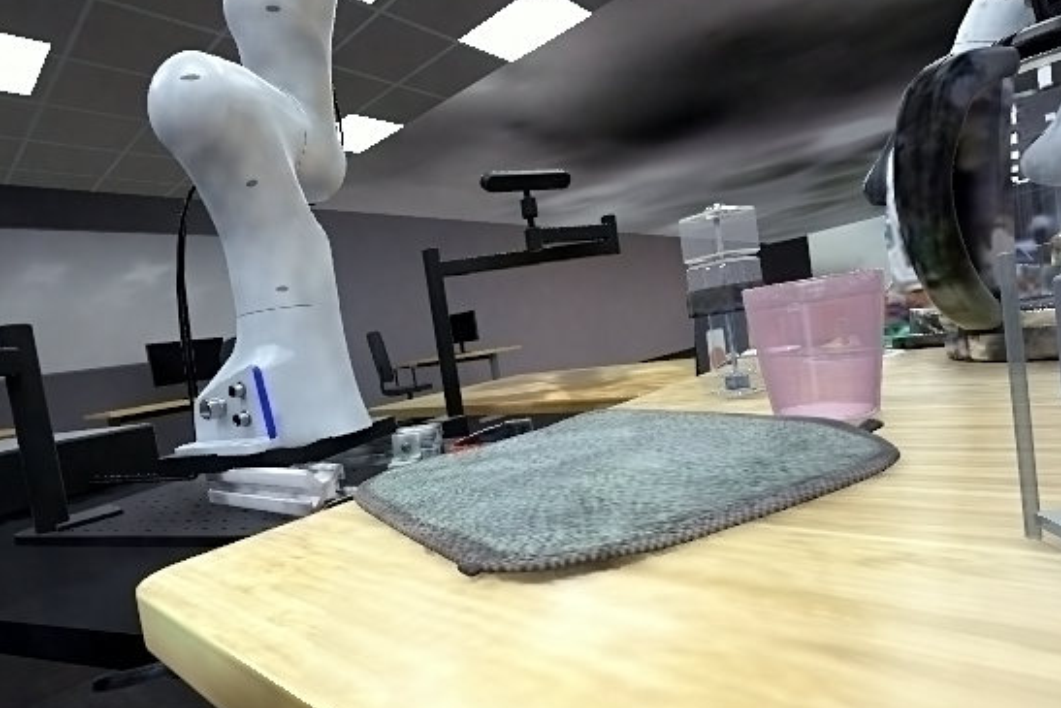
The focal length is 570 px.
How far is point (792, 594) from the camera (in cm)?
14.4
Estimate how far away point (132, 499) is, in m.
0.74
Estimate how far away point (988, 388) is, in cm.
35.0
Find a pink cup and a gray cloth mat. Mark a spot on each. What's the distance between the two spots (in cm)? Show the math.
Pink cup: at (805, 352), depth ≈ 31.9 cm
Gray cloth mat: at (600, 491), depth ≈ 24.6 cm
Offset in the image plane ≈ 14.6 cm
Depth offset = 31.9 − 24.6 = 7.3 cm
Distance = √(offset in the image plane² + depth offset²) = √(14.6² + 7.3²) = 16.3 cm
